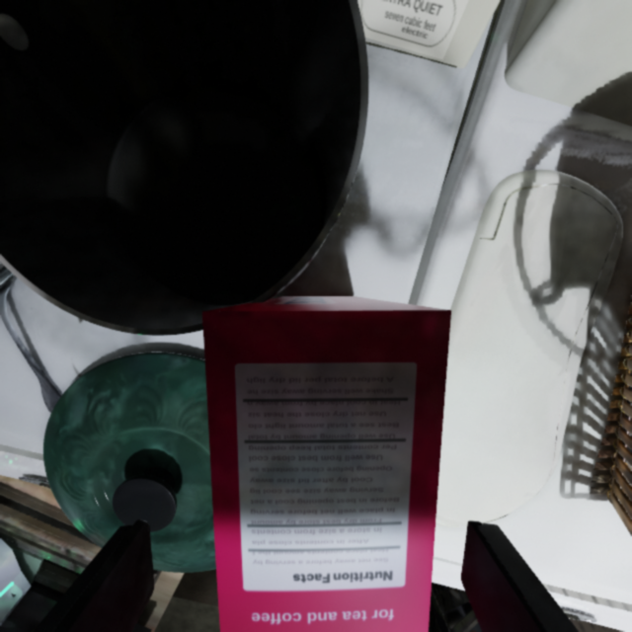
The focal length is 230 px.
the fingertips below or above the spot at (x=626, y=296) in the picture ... below
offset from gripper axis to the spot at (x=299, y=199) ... 12 mm to the left, then 145 mm up
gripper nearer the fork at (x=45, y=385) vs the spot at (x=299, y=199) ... the spot at (x=299, y=199)
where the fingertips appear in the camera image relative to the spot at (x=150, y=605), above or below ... above
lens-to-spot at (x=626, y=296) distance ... 197 mm
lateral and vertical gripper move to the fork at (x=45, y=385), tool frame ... 253 mm to the left, then 19 mm down
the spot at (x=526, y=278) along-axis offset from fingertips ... 124 mm
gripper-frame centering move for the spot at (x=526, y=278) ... 176 mm to the right, then 79 mm up
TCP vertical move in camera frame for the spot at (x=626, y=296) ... up
